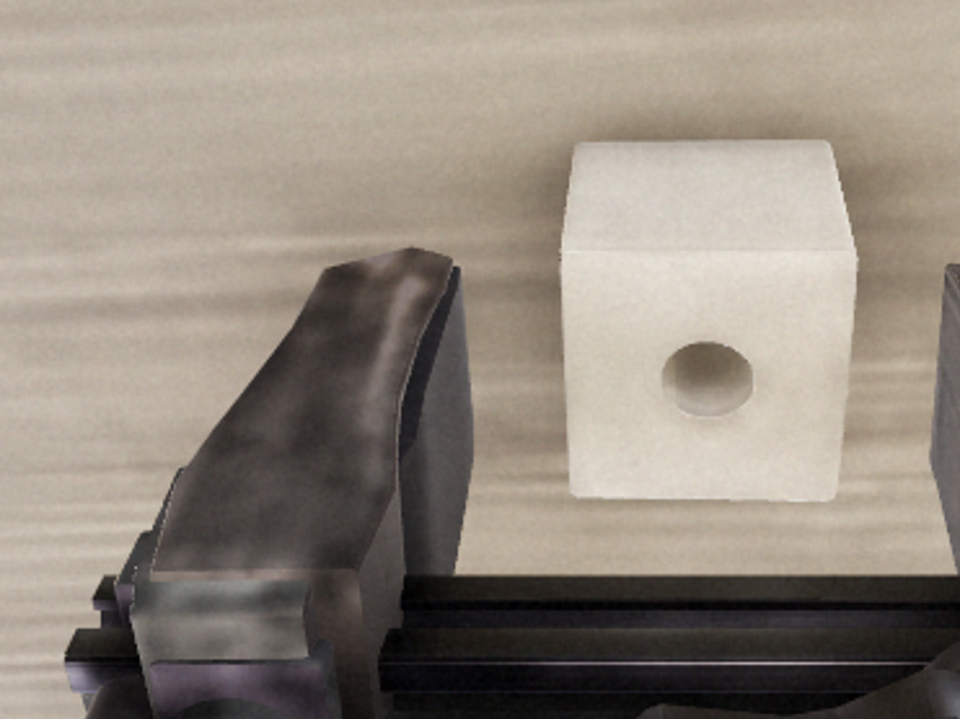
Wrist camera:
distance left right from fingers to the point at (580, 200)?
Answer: 0.5 inches to the left
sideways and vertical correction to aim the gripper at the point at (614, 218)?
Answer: 0.4 inches to the left; 0.5 inches up
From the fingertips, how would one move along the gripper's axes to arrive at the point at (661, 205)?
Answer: 0.2 inches to the left; 0.5 inches up; 0.3 inches forward
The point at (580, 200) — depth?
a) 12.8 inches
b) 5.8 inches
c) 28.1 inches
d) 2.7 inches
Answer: b
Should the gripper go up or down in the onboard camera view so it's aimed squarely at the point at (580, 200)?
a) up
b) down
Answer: a
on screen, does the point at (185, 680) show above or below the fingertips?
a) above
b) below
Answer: b
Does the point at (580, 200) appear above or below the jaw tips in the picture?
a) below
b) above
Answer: b
